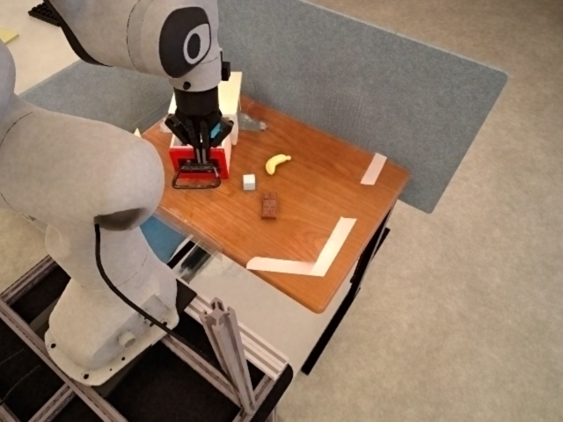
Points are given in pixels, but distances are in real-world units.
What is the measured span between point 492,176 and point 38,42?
5.916 ft

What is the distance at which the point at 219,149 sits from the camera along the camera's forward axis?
781mm

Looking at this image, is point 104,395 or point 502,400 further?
point 502,400

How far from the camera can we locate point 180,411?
0.604 metres

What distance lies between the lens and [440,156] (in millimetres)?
805

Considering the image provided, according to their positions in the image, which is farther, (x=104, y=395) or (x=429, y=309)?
(x=429, y=309)

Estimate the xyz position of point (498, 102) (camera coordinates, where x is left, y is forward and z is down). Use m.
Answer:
(-1.158, 2.060, -0.581)

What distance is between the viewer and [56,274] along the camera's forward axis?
0.738 m

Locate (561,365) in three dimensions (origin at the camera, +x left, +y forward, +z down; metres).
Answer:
(-0.921, 1.271, 0.508)

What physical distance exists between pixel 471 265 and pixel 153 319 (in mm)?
1424

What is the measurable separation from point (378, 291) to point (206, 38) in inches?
44.55

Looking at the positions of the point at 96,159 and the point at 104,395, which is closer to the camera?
the point at 96,159

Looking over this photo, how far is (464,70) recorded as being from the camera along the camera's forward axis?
65.9cm

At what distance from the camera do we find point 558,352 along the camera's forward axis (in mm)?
1296

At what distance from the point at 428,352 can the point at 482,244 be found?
52.4cm

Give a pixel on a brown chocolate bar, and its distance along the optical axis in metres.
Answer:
[271,200], 0.798 metres

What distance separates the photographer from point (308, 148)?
0.907 metres

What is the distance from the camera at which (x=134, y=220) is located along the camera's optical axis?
36.9 centimetres
